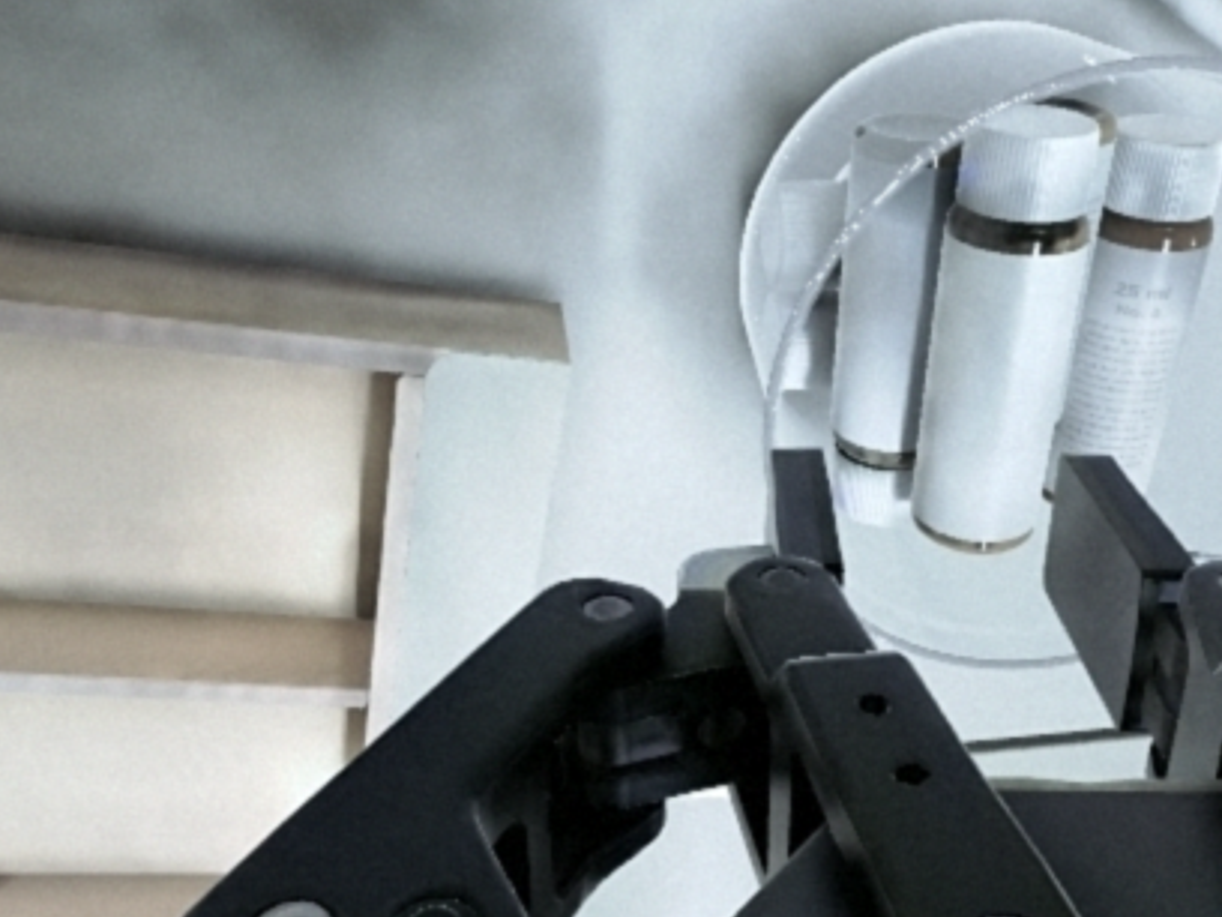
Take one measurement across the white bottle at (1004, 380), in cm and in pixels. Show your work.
Actual size ≈ 2.3 cm
Edges: (926, 371), (1059, 387)
Size in pixels = √((1059 − 926)² + (387 − 371)²) = 134 px
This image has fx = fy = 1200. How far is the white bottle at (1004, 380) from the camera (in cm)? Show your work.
Distance from the camera = focal length × actual size ÷ size in pixels = 1200 × 2.3 ÷ 134 = 20.6 cm
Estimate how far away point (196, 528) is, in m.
0.27
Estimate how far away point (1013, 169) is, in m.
0.19
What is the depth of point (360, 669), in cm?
27.5
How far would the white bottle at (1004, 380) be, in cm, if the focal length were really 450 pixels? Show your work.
Distance from the camera = focal length × actual size ÷ size in pixels = 450 × 2.3 ÷ 134 = 7.7 cm
